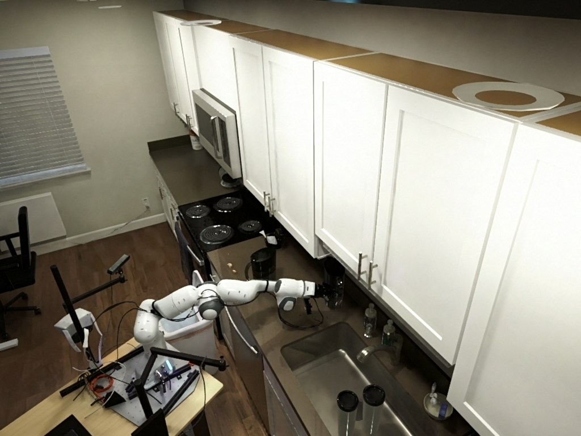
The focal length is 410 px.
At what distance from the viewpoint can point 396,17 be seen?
1.489 m

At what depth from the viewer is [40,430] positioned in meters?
1.943

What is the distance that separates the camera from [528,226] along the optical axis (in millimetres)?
890

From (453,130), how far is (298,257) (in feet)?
5.988

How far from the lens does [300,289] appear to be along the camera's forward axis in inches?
80.38

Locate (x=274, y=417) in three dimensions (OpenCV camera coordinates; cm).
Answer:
(-9.3, 114.2, 232.0)

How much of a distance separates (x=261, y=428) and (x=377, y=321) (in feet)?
3.830

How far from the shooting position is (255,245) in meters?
2.867

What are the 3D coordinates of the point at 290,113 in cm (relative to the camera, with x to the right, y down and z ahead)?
(-0.1, -46.7, 180.7)

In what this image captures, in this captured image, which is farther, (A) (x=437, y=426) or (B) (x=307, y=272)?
(B) (x=307, y=272)

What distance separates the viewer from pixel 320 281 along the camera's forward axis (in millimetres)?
2513

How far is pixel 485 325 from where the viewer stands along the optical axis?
3.514ft

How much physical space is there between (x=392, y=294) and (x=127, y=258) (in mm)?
1687

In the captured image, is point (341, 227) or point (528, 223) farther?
point (341, 227)

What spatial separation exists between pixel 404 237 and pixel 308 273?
52.75 inches

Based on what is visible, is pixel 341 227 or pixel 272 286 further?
pixel 272 286

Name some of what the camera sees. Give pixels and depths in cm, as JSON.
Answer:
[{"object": "lidded container", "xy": [370, 402], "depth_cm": 176.6}, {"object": "door", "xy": [295, 133], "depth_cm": 181.4}]

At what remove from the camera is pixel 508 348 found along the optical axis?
3.395 feet
